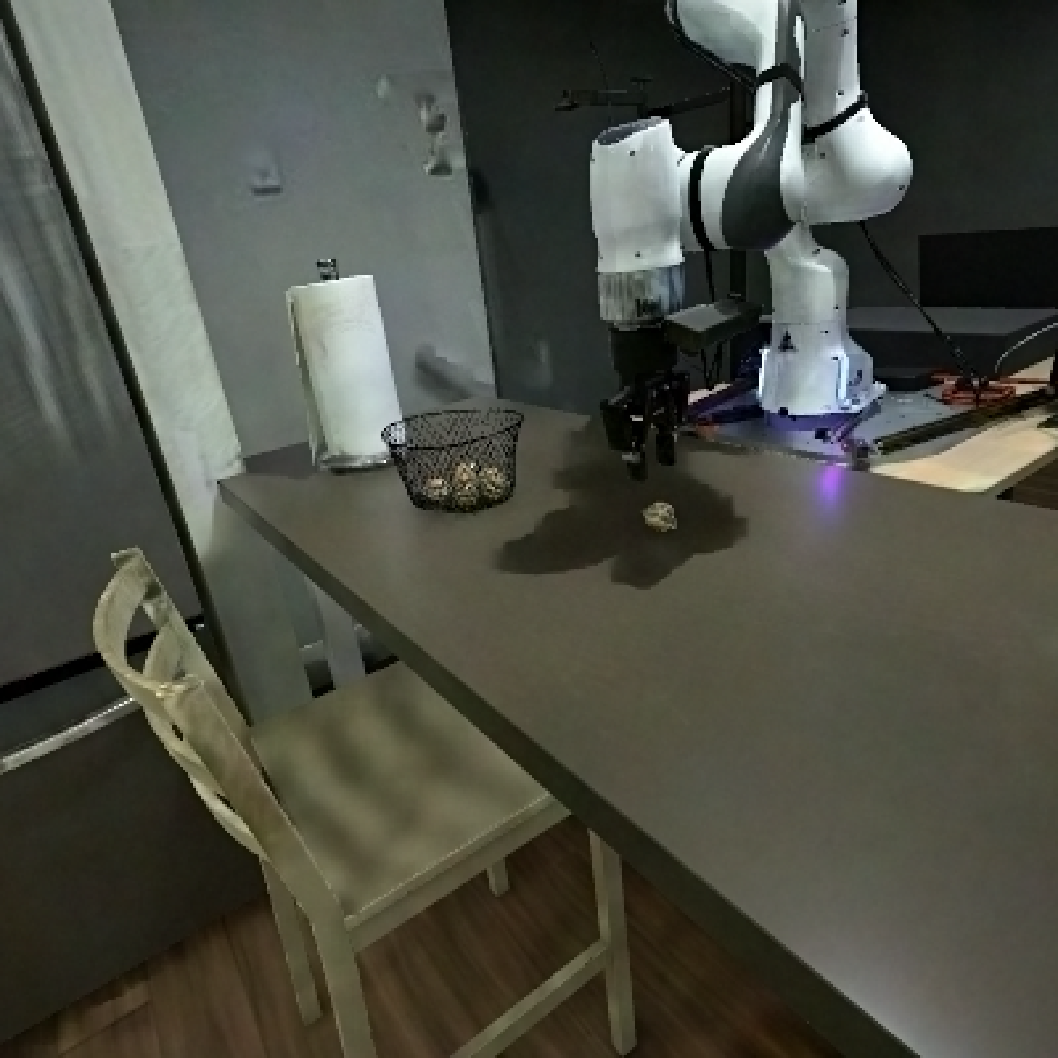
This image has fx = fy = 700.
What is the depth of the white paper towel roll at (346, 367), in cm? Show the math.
Physical size: about 15.8 cm
Edge pixels: (299, 375), (388, 360)
Size in the image = sqrt((388 - 299)^2 + (375 - 360)^2) = 90 px
Depth = focal length * physical size / size in the image = 700 * 15.8 / 90 = 122.9 cm
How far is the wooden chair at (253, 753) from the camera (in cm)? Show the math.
Physical size: about 49.0 cm
Edge pixels: (95, 613), (425, 907)
Size in the image = sqrt((425 - 95)^2 + (907 - 613)^2) = 442 px
Depth = focal length * physical size / size in the image = 700 * 49.0 / 442 = 77.6 cm
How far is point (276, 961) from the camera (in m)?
1.380
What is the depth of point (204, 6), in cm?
162.1
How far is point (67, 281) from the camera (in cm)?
100.7
